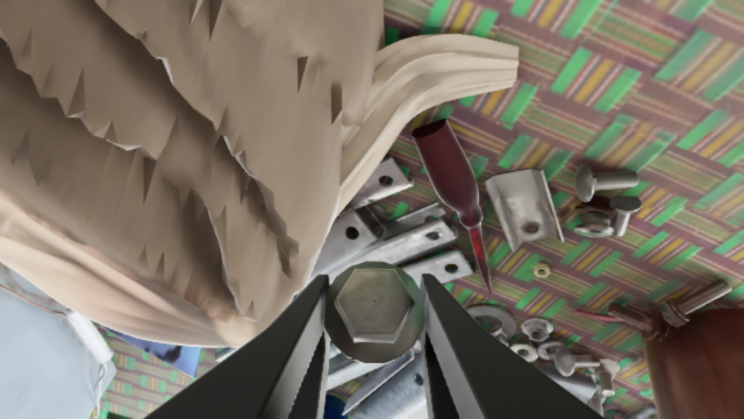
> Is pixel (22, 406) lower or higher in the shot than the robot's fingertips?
Lower.
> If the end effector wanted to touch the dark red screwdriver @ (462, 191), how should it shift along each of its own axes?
Right 5.8 cm, down 5.8 cm, forward 16.4 cm.
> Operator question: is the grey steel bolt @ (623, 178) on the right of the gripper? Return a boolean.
True
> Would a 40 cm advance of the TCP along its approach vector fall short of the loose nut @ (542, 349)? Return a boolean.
False
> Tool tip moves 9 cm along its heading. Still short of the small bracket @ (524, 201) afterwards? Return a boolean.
True
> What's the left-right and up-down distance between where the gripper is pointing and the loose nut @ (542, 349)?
Right 15.2 cm, down 23.1 cm.
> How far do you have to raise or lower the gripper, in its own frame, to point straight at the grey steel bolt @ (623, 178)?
Down 4.3 cm.
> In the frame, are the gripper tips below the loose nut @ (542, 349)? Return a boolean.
False.
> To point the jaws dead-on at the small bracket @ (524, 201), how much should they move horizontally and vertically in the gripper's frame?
Right 10.6 cm, down 7.4 cm.
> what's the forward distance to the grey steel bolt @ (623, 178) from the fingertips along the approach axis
15.4 cm.
